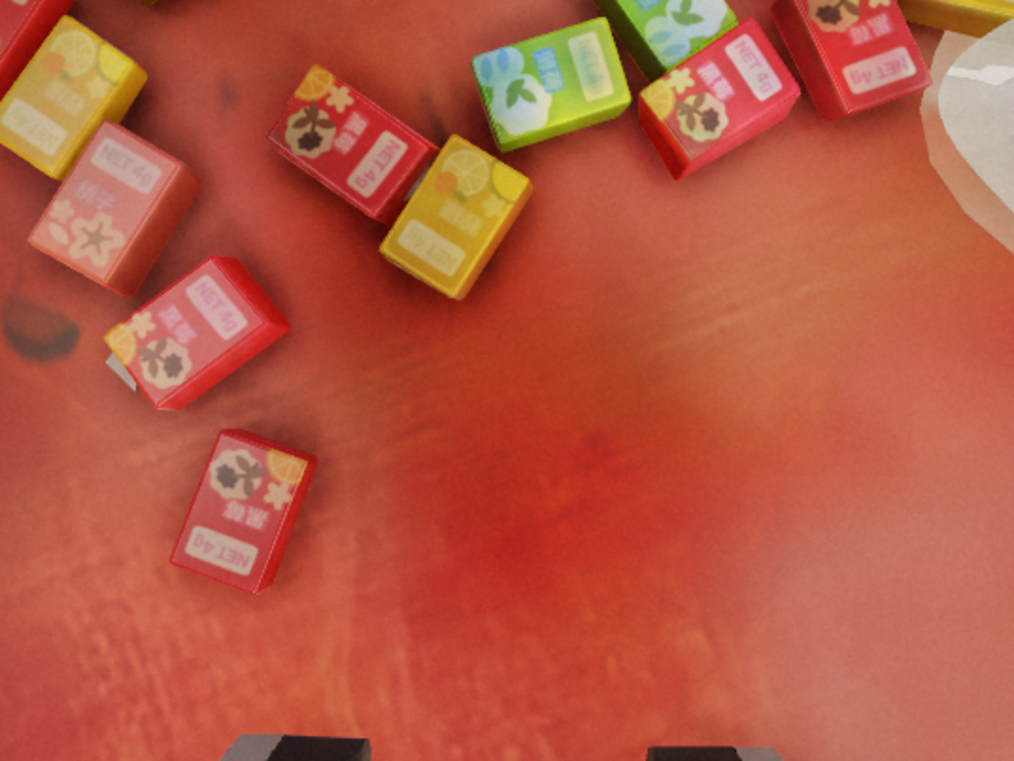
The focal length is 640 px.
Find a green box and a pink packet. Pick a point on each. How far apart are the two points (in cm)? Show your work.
Green box: at (576, 76), depth ≈ 11.4 cm
Pink packet: at (121, 197), depth ≈ 11.2 cm
Difference in the image plane ≈ 8.3 cm
Depth difference = 11.4 − 11.2 = 0.2 cm
Total distance = √(difference in the image plane² + depth difference²) = √(8.3² + 0.2²) = 8.3 cm
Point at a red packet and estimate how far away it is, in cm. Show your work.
Position in the image: (238, 314)
Edges: (127, 383), (258, 286)
Span in pixels = √((258 − 127)² + (383 − 286)²) = 163 px
True span ≈ 2.9 cm
Depth = focal length × true span ÷ span in pixels = 640 × 2.9 ÷ 163 = 11.4 cm
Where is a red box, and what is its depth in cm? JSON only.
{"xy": [867, 61], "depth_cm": 11.5}
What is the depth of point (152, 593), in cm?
11.7
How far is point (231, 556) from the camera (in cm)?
11.1
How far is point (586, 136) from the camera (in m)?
0.121
